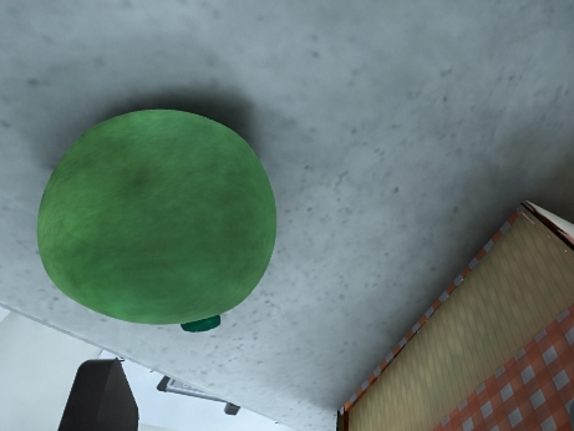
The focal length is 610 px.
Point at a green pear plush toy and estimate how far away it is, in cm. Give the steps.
Position in the image: (164, 211)
Edge pixels: (42, 197), (276, 236)
Apparent size = √((276 - 42)² + (236 - 197)²) = 237 px
Actual size ≈ 6.1 cm
Depth = focal length × actual size / apparent size = 610 × 6.1 / 237 = 15.7 cm
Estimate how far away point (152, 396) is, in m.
0.516
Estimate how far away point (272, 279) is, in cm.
23.9
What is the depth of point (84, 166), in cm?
15.7
